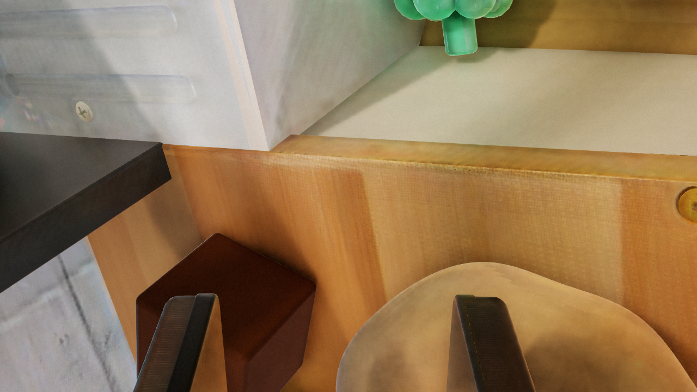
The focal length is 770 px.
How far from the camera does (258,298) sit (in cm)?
20.1

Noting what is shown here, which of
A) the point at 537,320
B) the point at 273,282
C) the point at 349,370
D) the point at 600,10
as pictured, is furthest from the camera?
the point at 600,10

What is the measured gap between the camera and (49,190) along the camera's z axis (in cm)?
20.0

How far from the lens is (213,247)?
0.214 m

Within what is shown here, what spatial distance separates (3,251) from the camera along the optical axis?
179mm

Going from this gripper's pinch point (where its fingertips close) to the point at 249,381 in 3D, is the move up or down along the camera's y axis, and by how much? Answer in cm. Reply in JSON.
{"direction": "down", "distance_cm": 2.5}

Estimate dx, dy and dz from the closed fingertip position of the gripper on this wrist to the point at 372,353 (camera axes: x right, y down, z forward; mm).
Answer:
(6, 9, 33)

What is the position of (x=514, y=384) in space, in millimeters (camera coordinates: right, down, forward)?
(19, 22, 90)

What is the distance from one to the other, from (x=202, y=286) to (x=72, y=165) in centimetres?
5.1

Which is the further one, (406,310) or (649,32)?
(649,32)

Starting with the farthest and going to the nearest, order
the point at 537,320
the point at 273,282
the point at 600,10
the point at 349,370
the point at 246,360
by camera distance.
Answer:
the point at 600,10, the point at 273,282, the point at 246,360, the point at 349,370, the point at 537,320

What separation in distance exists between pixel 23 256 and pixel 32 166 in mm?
43

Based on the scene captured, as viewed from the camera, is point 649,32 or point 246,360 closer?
point 246,360

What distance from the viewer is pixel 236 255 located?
0.213 meters

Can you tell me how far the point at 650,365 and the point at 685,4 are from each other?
0.128 meters

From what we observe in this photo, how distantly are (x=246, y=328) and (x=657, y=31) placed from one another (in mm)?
143

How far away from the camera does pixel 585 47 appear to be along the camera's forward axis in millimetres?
233

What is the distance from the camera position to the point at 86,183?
200 mm

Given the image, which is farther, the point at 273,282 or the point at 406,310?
the point at 273,282

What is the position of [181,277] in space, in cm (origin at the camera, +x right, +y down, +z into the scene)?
(-4.4, 2.1, 20.3)

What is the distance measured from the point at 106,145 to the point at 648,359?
157 mm

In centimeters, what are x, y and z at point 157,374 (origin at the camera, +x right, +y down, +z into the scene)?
(-2.3, 2.1, 9.2)

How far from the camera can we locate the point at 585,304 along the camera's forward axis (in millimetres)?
140

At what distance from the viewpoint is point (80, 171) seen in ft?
0.682

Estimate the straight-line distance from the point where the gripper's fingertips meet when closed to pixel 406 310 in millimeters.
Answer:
36

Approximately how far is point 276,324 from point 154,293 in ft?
0.105

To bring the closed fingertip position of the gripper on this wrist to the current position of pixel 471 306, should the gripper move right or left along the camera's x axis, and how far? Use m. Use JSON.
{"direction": "right", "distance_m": 0.018}
